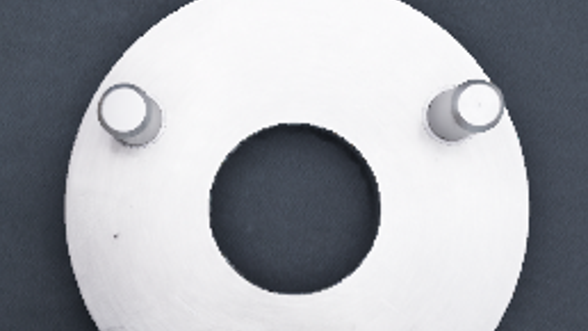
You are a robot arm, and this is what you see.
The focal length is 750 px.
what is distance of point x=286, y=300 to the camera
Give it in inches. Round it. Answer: 9 in
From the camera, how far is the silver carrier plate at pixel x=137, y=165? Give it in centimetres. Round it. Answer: 22 cm
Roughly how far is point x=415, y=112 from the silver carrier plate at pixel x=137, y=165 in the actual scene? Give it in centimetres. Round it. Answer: 8 cm
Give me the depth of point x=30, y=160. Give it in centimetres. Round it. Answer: 23 cm
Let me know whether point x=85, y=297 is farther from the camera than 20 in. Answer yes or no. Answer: no
